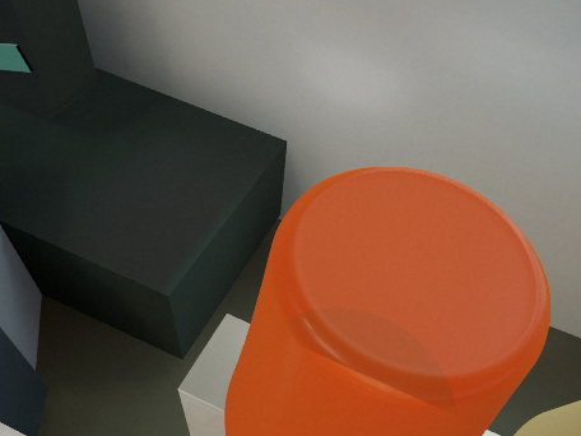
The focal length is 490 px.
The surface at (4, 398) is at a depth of 30.4 in.
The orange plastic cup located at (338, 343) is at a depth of 3.2 in.
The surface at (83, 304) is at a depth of 39.7 in.
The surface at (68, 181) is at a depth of 37.8 in.
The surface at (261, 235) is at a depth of 46.6 in.
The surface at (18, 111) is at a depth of 42.3 in.
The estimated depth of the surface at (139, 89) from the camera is 45.6 in.
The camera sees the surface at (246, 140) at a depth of 42.5 in.
